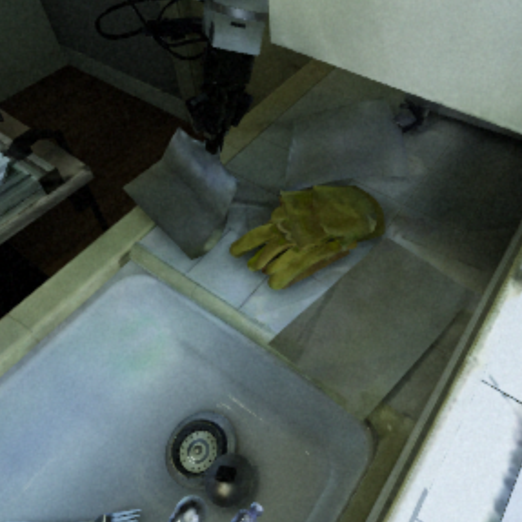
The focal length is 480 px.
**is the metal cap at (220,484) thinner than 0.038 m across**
No

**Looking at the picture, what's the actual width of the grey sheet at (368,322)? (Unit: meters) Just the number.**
0.164

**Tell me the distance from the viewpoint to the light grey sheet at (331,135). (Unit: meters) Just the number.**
0.913

